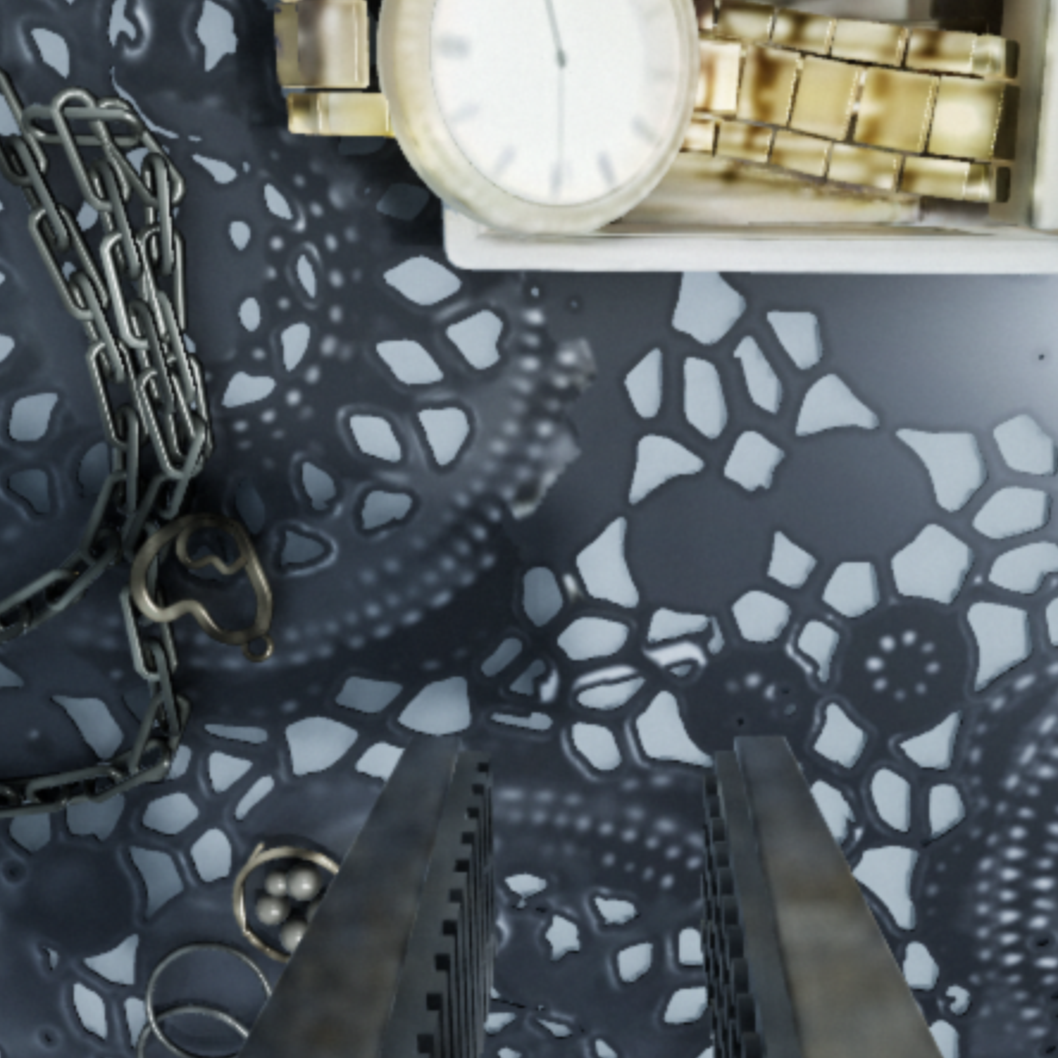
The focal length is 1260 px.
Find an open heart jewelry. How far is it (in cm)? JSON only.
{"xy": [253, 570], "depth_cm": 18.0}
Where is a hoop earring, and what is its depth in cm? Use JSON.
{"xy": [287, 882], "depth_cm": 19.1}
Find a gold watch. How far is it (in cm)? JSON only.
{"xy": [594, 98], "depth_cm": 13.2}
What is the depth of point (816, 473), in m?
0.173
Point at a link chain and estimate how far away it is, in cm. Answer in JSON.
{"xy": [179, 368], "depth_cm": 17.0}
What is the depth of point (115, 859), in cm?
19.7
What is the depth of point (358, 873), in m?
0.096
